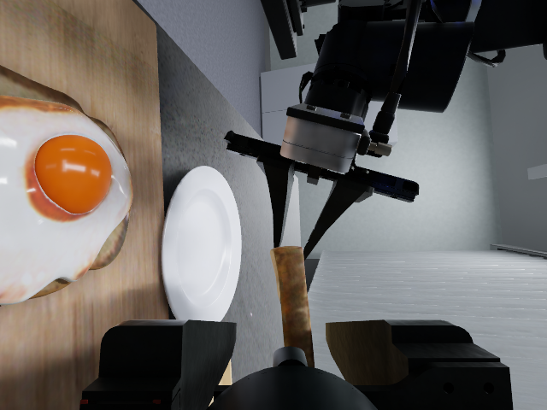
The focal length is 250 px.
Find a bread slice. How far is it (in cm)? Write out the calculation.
Pixel: (295, 284)
Endpoints: (281, 308), (308, 306)
Size in the image = √((308 - 281)² + (308 - 306)²) = 27 px
True size ≈ 1.5 cm
Depth = focal length × true size / size in the image = 250 × 1.5 / 27 = 13.9 cm
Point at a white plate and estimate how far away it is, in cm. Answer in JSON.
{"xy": [214, 266], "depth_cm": 36.0}
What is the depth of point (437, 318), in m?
1.10
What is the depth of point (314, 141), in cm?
14.0
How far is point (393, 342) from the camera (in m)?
0.09
